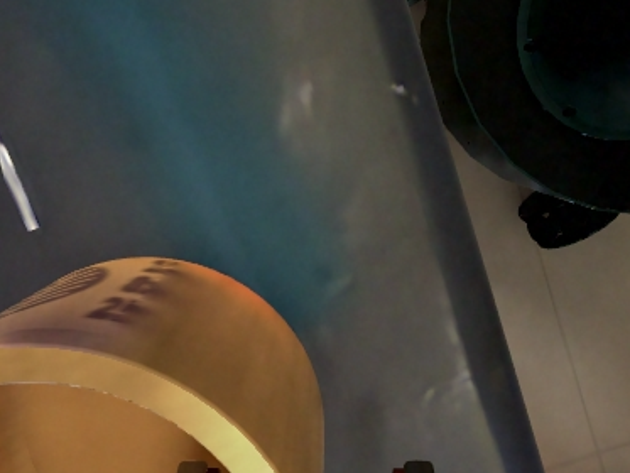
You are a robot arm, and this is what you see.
Which of the two, the surface at x=624, y=173 or the small white strip at pixel x=17, y=193, is further from the camera? Answer in a sentence.

The surface at x=624, y=173, it's more distant.

what depth is the surface at x=190, y=387 at
I need it in cm. Round it. Tell me briefly.

Somewhere near 9 cm.

Say the depth of the surface at x=130, y=330. I need it in cm. Round it. Tell me briefly.

Looks like 10 cm.

Depth to the surface at x=575, y=235, please. I need it in cm. Round it. Tell me briefly.

Maybe 83 cm.

Can you tell how far the surface at x=53, y=431 is from the camera (cm)? Round it. Tell me briefly.

Estimated at 15 cm.

